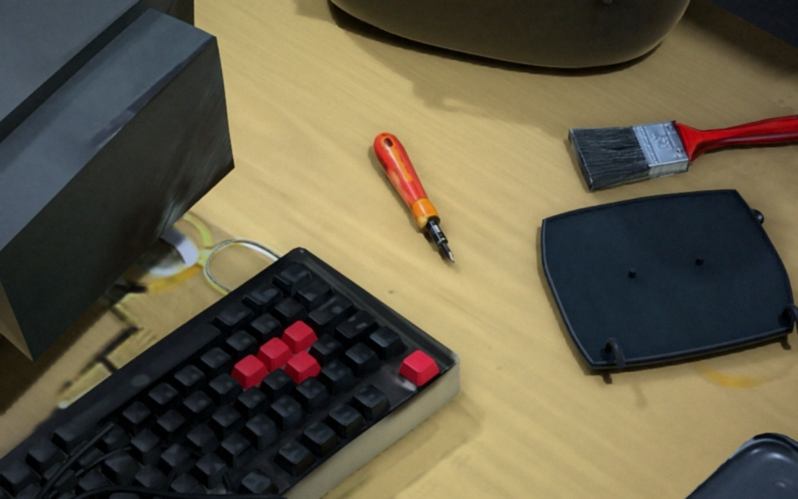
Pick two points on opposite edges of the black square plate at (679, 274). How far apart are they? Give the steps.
Real size ≈ 14.7 cm
Edges: (553, 297), (779, 256)
Apparent size = √((779 − 553)² + (297 − 256)²) = 230 px
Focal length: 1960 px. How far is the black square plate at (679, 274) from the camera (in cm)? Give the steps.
Depth = focal length × real size ÷ apparent size = 1960 × 14.7 ÷ 230 = 125.3 cm
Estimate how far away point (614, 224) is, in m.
1.238
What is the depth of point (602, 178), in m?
1.258
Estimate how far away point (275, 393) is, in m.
1.113
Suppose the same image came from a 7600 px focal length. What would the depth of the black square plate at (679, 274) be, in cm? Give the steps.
Depth = focal length × real size ÷ apparent size = 7600 × 14.7 ÷ 230 = 485.7 cm
